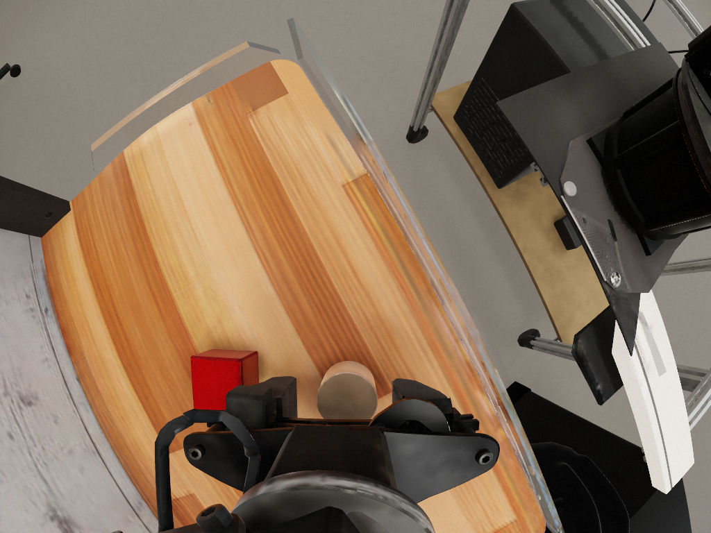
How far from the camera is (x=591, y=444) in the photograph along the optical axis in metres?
0.367

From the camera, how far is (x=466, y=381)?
183mm

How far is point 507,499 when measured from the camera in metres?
0.175

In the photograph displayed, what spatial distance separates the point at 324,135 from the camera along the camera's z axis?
0.196m

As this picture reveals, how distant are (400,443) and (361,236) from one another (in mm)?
121

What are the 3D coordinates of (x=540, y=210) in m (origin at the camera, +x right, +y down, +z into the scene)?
(0.340, -0.103, 0.565)

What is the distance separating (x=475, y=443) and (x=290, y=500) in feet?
0.223

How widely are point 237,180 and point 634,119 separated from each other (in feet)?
0.809

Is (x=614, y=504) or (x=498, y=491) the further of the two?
(x=614, y=504)

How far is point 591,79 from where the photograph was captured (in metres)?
0.186

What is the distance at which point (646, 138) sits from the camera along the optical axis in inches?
5.20

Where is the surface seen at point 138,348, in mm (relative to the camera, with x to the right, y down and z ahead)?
(-139, 52, 186)

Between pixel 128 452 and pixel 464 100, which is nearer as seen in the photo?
pixel 128 452

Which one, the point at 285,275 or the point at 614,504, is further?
the point at 614,504

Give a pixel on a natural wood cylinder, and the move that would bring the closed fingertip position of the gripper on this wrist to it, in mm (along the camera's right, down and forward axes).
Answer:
[351,394], offset (4, -5, -3)

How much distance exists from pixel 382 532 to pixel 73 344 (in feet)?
0.826

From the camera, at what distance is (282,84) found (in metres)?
0.200

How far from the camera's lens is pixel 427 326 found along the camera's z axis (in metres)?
0.186
